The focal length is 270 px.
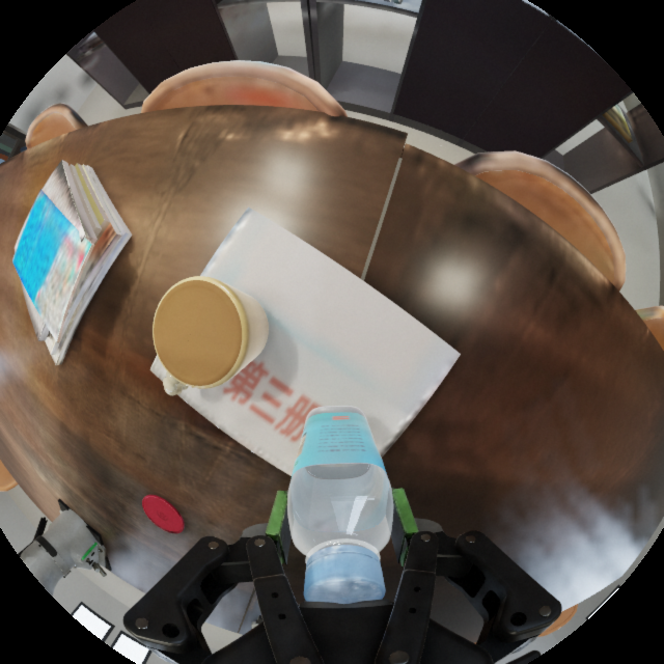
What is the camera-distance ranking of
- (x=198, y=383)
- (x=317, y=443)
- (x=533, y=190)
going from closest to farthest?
(x=317, y=443) < (x=198, y=383) < (x=533, y=190)

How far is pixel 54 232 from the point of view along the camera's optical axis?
0.216 meters

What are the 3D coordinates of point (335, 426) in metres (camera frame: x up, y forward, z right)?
(-0.067, 0.179, 0.003)

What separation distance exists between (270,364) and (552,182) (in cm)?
49.7

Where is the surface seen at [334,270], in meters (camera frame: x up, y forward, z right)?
(0.065, 0.273, 0.003)

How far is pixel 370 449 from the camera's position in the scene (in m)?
0.146

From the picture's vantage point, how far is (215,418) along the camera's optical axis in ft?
0.931

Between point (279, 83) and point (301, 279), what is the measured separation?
0.325 metres

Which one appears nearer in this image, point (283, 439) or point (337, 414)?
point (337, 414)

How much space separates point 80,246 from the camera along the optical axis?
0.713 feet

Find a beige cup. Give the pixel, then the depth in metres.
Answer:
(188,323), 0.188 metres

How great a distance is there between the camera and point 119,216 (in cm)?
29.7

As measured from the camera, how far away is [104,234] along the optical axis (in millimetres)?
264

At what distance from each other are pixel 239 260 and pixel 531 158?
439 mm

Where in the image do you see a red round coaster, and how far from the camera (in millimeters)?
[170,525], 325 millimeters

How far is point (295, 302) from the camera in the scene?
0.275 metres

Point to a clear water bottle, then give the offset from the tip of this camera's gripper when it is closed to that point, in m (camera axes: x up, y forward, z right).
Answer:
(338, 490), offset (0.023, -0.022, -0.001)

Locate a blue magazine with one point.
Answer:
[54, 284]

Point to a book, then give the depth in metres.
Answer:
[62,201], 0.216 metres

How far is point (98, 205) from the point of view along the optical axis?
25.1 centimetres

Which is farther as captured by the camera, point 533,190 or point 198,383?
point 533,190

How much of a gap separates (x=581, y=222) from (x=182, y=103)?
0.786 metres
